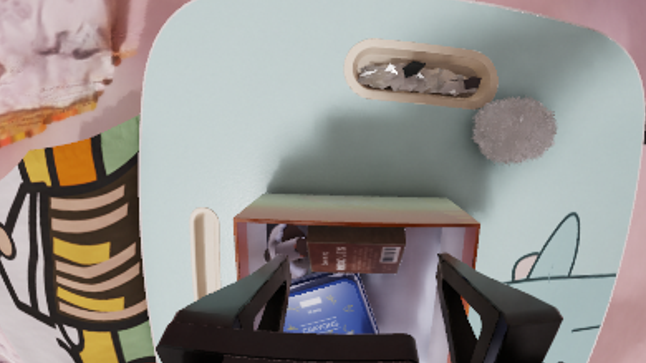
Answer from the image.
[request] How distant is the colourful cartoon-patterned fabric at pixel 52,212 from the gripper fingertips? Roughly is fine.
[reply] ~23cm.
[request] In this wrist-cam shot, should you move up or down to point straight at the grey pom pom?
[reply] Up.
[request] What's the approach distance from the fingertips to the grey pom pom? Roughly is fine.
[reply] ~6cm.
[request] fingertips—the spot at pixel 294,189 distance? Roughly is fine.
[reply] ~9cm.
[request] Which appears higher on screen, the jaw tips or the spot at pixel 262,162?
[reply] The spot at pixel 262,162.
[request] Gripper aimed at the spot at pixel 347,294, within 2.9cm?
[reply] No.
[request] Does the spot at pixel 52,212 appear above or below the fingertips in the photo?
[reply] Above.
